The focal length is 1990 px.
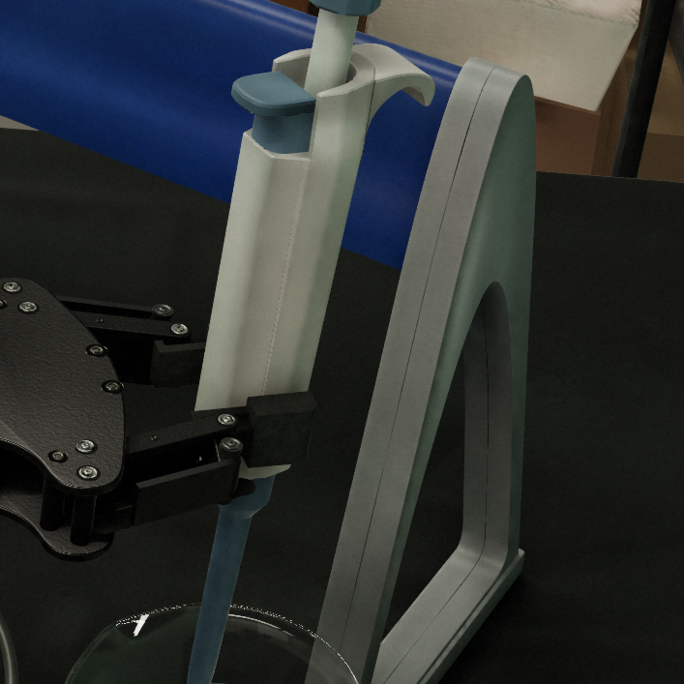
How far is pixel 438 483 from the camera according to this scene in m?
0.873

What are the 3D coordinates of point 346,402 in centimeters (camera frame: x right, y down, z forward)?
(0.2, 2.8, 91.4)

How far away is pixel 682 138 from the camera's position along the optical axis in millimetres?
1959

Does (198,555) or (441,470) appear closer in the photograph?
(198,555)

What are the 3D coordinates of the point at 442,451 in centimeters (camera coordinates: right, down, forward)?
(4.5, 4.9, 89.1)

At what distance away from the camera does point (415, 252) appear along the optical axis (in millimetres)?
630

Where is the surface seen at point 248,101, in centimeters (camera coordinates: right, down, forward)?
(-2.2, -5.8, 47.5)

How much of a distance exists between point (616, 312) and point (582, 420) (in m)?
0.092

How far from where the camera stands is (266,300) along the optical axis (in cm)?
50.6

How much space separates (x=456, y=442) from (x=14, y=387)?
419 millimetres

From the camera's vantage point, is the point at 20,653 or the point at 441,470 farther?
the point at 441,470

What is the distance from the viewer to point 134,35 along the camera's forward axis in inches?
26.28

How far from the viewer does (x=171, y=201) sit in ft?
3.409

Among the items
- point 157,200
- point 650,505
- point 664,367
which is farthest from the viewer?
point 157,200

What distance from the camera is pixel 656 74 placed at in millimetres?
1419

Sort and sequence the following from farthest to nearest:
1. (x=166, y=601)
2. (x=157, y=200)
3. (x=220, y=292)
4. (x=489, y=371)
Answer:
1. (x=157, y=200)
2. (x=166, y=601)
3. (x=489, y=371)
4. (x=220, y=292)

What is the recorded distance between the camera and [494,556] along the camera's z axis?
2.645 feet

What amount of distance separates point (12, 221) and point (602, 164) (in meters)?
1.256

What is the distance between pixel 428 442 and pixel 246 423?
0.150 metres

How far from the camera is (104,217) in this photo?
1022 millimetres

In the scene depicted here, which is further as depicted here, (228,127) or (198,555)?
(198,555)

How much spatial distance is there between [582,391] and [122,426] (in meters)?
0.471

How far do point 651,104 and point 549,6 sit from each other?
0.534 m
